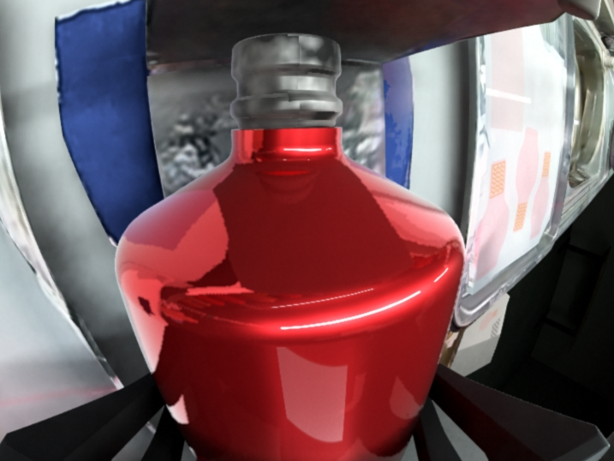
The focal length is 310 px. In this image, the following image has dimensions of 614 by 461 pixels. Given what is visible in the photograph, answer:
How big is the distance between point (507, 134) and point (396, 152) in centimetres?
12.6

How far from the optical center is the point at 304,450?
0.047 meters

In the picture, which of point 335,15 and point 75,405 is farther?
point 75,405

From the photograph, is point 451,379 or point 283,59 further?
point 451,379

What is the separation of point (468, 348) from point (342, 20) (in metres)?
0.987

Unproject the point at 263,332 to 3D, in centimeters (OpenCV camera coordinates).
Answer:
(-0.5, 1.3, 3.7)

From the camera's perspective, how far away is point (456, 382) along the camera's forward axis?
0.071 m

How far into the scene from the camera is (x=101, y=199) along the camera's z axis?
0.097m

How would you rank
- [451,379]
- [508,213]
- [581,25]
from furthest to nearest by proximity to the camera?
[581,25]
[508,213]
[451,379]

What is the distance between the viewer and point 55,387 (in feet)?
0.274

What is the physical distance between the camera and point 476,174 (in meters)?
0.172

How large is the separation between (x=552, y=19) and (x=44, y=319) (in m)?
0.182

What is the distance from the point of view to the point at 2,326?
0.069 meters

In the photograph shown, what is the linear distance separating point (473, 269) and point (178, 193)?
24.0 cm

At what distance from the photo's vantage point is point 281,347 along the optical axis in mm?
37

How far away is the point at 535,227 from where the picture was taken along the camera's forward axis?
29.7 cm

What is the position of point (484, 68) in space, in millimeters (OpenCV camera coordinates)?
(107, -98, 148)
